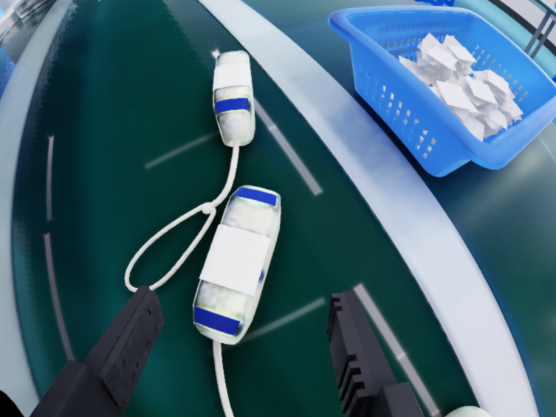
Distance between the blue plastic basket at pixel (535, 104) and the white rectangular label at pixel (226, 266) please
Measure in millimetres. Just the number.
339
What's the z-distance of the white rectangular label at pixel (226, 266) from the camera? Measure in millimetres. Just the number.
121
Quick sanity check: the surface at (238, 320) more than 47 millimetres out from the camera? (Y/N)
Y
Which one is more in the foreground, the surface at (156, 208) or the surface at (237, 256)?
surface at (237, 256)
Distance of the surface at (458, 189) relative to the surface at (425, 78)? Measure in millimetres. Just the number.
108
Estimate how far from the lens the surface at (458, 189) is. Measure in millimetres. Just the number.
175
From where this photo was taken, how far away is the blue plastic basket at pixel (535, 104)? Measure in millimetres. Just the number.
174
